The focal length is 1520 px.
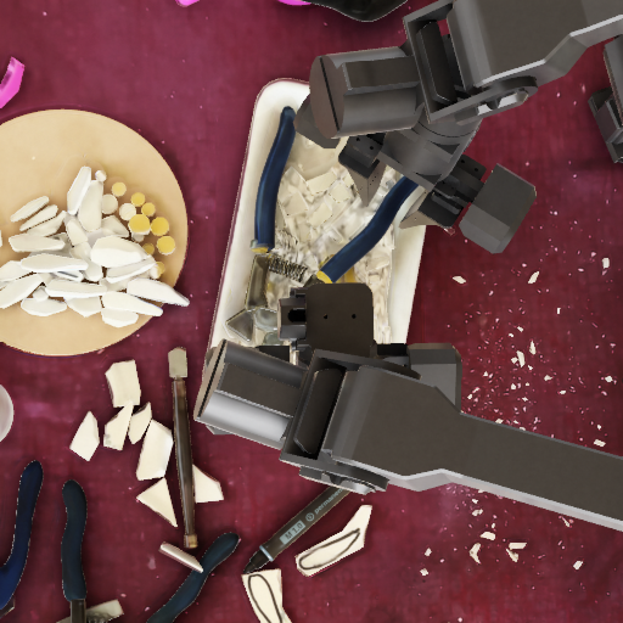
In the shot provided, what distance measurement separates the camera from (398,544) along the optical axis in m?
1.231

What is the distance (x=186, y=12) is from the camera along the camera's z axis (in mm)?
1300

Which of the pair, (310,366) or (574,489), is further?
(310,366)

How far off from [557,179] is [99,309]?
0.401 metres

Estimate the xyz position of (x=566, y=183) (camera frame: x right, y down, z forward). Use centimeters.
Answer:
(21.6, -10.9, 129.3)

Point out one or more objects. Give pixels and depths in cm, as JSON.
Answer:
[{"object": "smooth white shard", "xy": [111, 253], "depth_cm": 123.6}, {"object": "dark blue nippers", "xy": [73, 549], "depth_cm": 120.2}, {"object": "dark marker", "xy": [282, 539], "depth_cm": 121.1}, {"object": "diamond shaped cream shard", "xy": [82, 445], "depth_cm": 122.5}]

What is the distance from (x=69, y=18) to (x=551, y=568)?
0.610m

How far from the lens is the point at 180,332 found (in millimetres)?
1252

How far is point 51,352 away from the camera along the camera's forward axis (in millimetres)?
1238

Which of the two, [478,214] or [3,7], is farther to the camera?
[3,7]

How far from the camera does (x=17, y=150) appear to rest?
1267 mm

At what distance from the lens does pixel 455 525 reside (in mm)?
1236

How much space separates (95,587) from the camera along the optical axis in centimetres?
121.2

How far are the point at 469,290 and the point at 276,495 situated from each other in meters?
0.234

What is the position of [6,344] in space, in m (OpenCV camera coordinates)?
(-0.248, 0.027, 1.242)

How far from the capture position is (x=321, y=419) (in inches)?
38.29

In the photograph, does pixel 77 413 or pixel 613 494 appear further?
pixel 77 413

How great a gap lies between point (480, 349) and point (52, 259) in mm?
358
